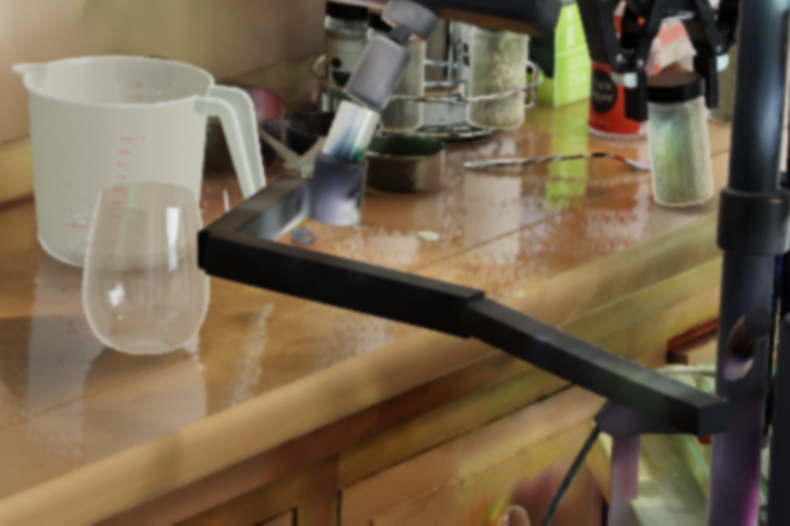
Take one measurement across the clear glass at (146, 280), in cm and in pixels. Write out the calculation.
Physical size ≈ 11.3 cm
Endpoints: (146, 182), (146, 354)
Size in the image = 354 - 182 = 172 px
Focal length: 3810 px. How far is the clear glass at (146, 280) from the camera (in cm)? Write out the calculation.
Distance = focal length * physical size / size in the image = 3810 * 11.3 / 172 = 250.3 cm
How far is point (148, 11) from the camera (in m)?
2.80
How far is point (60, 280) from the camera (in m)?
2.52
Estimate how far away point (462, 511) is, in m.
2.58
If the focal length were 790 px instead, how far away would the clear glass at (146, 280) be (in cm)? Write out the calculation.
Distance = focal length * physical size / size in the image = 790 * 11.3 / 172 = 51.9 cm
